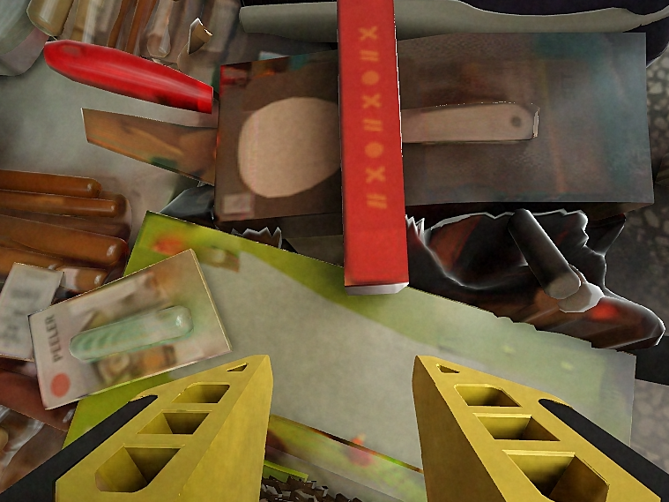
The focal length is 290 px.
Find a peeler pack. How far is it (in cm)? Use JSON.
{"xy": [159, 323], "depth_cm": 17.8}
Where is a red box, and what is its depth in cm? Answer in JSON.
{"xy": [358, 83], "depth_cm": 14.4}
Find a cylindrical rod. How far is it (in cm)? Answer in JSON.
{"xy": [542, 256], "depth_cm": 15.4}
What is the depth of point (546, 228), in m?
0.196
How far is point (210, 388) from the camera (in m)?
0.075
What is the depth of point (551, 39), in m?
0.198
